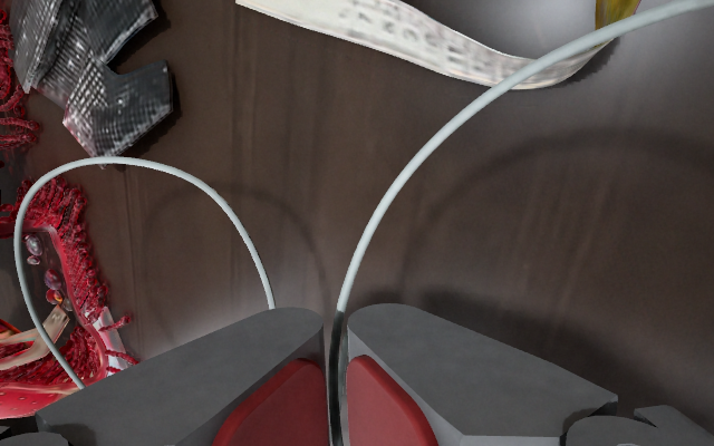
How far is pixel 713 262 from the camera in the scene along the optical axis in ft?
0.39

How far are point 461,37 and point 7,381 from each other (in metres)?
0.35

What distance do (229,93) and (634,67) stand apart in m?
0.16

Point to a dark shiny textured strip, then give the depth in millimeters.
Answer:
(104,122), 215 millimeters

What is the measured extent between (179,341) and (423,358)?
23.1 cm

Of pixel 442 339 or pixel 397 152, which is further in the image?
pixel 397 152

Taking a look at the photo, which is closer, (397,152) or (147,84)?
(397,152)

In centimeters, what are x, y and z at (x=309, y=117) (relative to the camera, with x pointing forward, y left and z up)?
(16.9, 2.1, 4.7)

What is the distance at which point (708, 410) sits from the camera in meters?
0.13

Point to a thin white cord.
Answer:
(637, 21)

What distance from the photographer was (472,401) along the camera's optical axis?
58 millimetres

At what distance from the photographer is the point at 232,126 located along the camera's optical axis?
189 millimetres

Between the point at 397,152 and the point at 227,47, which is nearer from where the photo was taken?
the point at 397,152

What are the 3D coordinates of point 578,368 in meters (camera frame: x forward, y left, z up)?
(0.144, -0.084, -0.055)

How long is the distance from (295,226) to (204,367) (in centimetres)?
12.0

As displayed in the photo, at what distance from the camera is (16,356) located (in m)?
0.27

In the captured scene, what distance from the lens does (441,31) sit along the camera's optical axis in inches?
4.95

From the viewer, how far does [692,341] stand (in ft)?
0.41

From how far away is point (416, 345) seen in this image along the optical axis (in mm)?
75
